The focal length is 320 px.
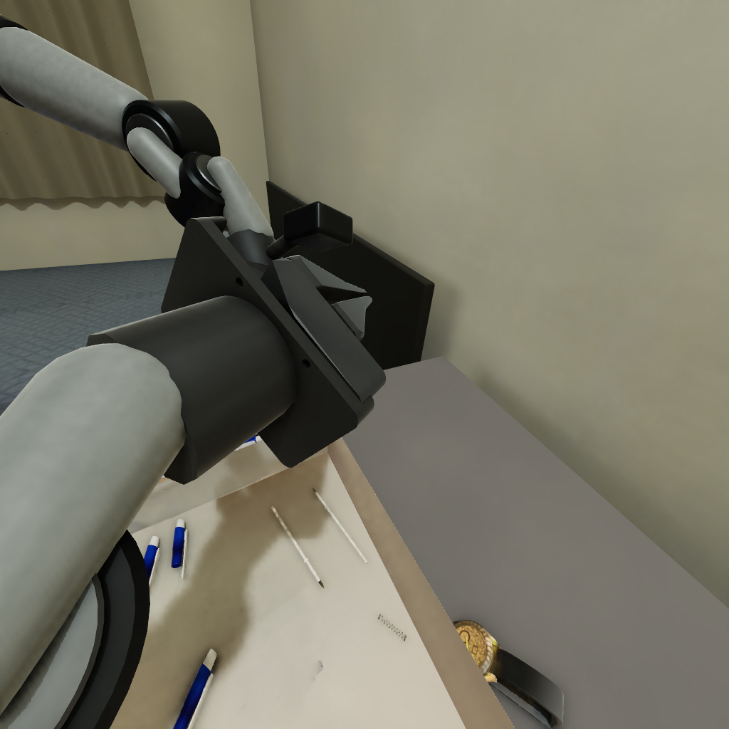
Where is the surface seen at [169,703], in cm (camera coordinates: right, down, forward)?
(-14.9, 25.9, 24.4)

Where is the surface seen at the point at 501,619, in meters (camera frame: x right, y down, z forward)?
(0.128, 0.239, 0.299)

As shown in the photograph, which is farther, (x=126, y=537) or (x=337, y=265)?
(x=337, y=265)

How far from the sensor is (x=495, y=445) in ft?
1.548

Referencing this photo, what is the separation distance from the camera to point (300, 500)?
1.259ft

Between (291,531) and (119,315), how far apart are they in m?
1.304

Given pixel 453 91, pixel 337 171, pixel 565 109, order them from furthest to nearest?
pixel 337 171 > pixel 453 91 > pixel 565 109

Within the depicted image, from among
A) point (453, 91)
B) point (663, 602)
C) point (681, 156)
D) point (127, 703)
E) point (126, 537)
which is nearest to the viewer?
point (126, 537)

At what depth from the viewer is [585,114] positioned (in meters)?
0.412

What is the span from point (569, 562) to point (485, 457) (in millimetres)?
145

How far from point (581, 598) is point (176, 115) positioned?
23.16 inches

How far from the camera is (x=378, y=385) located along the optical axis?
13.4 cm

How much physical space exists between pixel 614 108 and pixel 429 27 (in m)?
0.431

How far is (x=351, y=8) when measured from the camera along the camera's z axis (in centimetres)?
80.5

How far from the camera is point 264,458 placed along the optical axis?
38.3 centimetres

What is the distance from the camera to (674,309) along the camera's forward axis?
0.377 metres

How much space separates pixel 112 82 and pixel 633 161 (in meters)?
0.552

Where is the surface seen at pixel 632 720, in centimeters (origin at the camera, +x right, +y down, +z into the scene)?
(21.0, 27.9, 25.0)

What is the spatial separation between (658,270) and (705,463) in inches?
9.43

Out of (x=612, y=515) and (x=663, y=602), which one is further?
(x=612, y=515)

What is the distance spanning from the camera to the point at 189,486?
340mm

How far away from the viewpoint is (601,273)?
1.435 ft

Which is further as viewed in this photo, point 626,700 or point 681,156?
point 681,156
